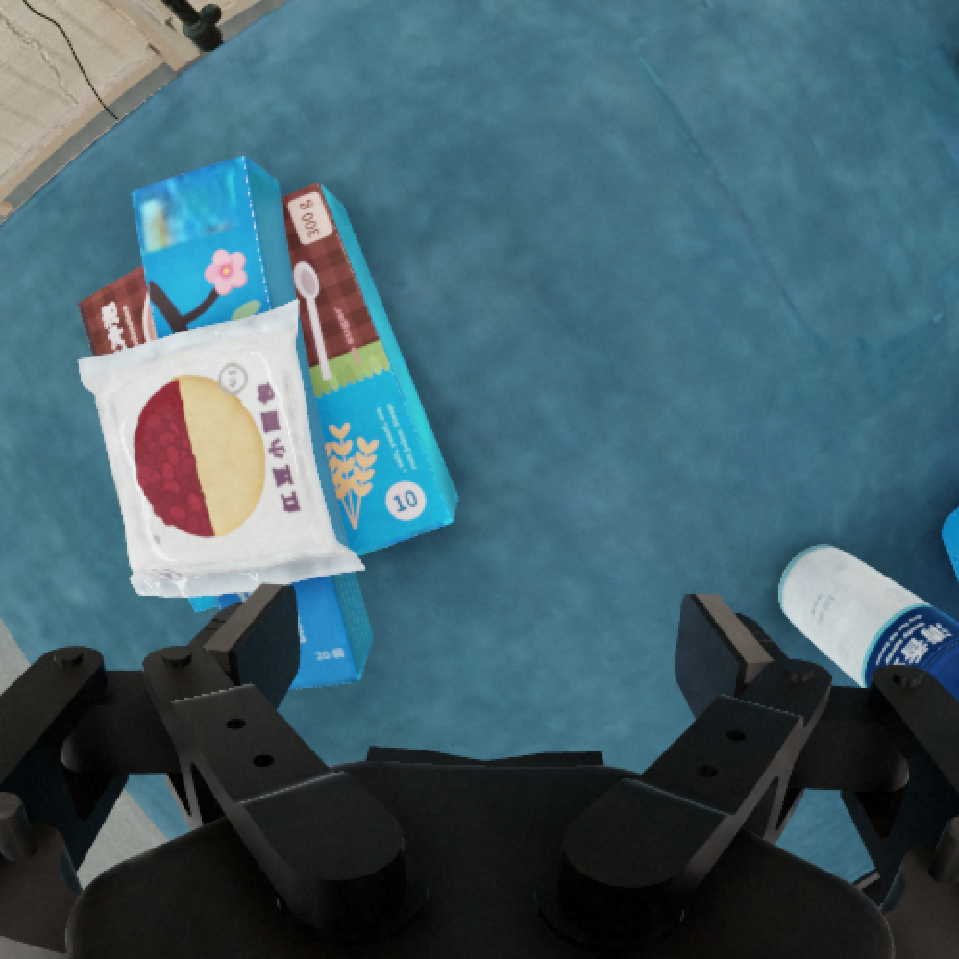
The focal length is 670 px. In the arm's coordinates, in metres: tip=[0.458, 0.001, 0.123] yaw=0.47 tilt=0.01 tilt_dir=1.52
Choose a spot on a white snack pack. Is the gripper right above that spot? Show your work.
White snack pack: pixel (191, 429)
Spot straight below the gripper: (488, 468)
Gap right in the image ~ -0.099 m
Gap up in the image ~ 0.035 m
Image right, in the arm's axes = (cos(yaw), sin(yaw)) = (cos(0.47), sin(0.47)) = (0.892, 0.453)
Image up, in the arm's axes = (-sin(yaw), cos(yaw)) = (-0.453, 0.892)
Move = gap right * image right + gap up * image up = -0.099 * (0.892, 0.453) + 0.035 * (-0.453, 0.892) = (-0.104, -0.014) m
Goal = tip + move = (0.458, 0.001) + (-0.104, -0.014) = (0.354, -0.013) m
Distance to move = sqrt((-0.104)**2 + (-0.014)**2) = 0.105 m
Lined up (within 0.02 m)? 0.105 >= 0.02, so no
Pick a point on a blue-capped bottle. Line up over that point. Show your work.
Blue-capped bottle: pixel (842, 606)
Spot straight below the gripper: (488, 468)
Gap right in the image ~ 0.167 m
Gap up in the image ~ -0.052 m
Image right, in the arm's axes = (cos(yaw), sin(yaw)) = (cos(0.47), sin(0.47)) = (0.892, 0.453)
Image up, in the arm's axes = (-sin(yaw), cos(yaw)) = (-0.453, 0.892)
Move = gap right * image right + gap up * image up = 0.167 * (0.892, 0.453) + (-0.052) * (-0.453, 0.892) = (0.173, 0.029) m
Goal = tip + move = (0.458, 0.001) + (0.173, 0.029) = (0.631, 0.030) m
Distance to move = sqrt(0.173**2 + 0.029**2) = 0.175 m
Lined up to begin with (within 0.02 m)? 0.175 >= 0.02, so no
